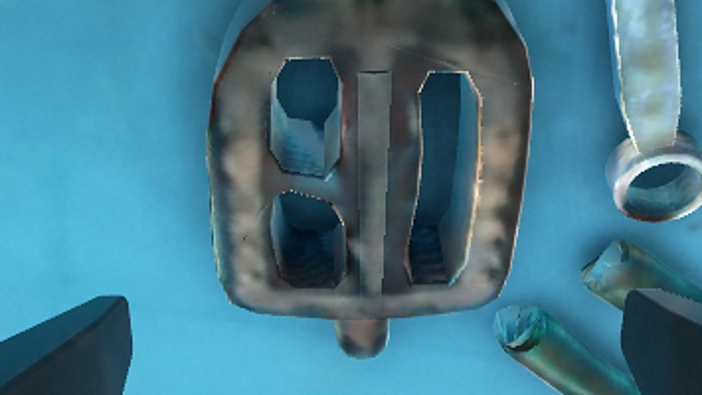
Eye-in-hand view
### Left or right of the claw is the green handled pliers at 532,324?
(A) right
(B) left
A

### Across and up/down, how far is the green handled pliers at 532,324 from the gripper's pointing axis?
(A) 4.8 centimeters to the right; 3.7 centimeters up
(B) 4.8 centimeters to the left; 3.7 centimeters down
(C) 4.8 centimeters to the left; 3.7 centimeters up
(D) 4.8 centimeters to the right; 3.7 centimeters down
D

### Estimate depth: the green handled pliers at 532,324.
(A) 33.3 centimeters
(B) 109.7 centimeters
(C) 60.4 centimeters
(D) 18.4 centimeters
D

